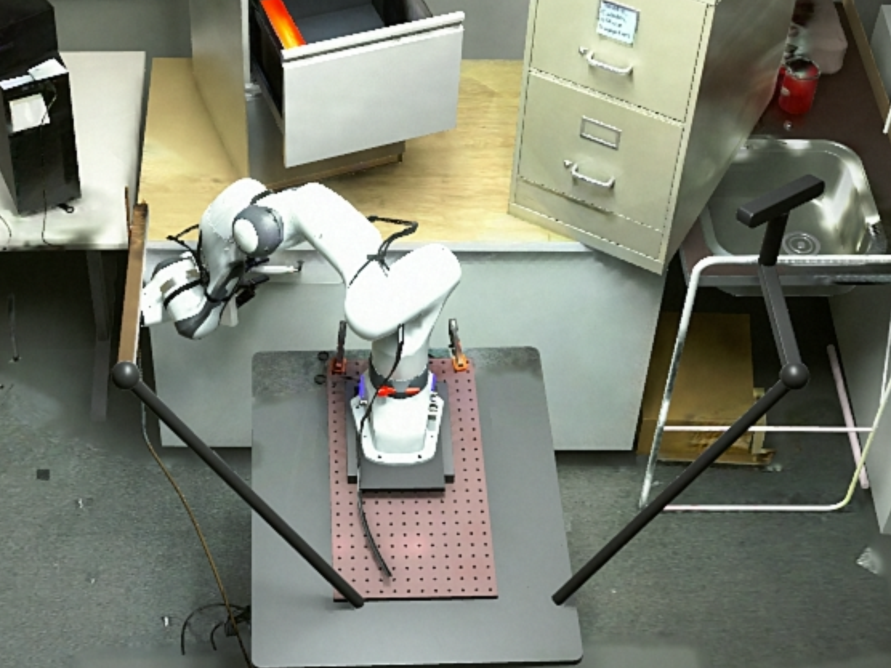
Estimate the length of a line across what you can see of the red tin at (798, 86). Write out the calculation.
True size ~ 13.7 cm
Opposite edges: (794, 113), (804, 57)
Size in the image = sqrt((804 - 794)**2 + (113 - 57)**2) = 57 px
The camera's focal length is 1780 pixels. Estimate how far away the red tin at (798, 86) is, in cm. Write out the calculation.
Distance = focal length * true size / size in the image = 1780 * 13.7 / 57 = 427.8 cm
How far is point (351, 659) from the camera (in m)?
3.241
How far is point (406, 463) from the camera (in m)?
3.491
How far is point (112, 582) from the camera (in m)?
4.415
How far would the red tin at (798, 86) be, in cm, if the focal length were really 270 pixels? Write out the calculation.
Distance = focal length * true size / size in the image = 270 * 13.7 / 57 = 64.9 cm
